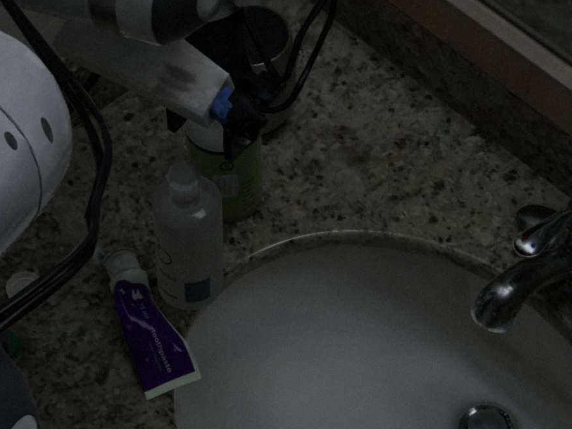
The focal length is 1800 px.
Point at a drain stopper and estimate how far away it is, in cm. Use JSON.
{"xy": [490, 422], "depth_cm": 166.1}
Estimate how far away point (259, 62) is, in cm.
172.1
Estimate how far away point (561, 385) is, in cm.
166.5
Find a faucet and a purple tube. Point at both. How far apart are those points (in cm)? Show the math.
Faucet: at (526, 242), depth ≈ 146.4 cm
Purple tube: at (161, 354), depth ≈ 153.2 cm
Offset in the image plane ≈ 31.6 cm
Depth offset = 153.2 - 146.4 = 6.8 cm
Distance = √(offset in the image plane² + depth offset²) = √(31.6² + 6.8²) = 32.3 cm
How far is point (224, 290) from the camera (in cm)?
163.6
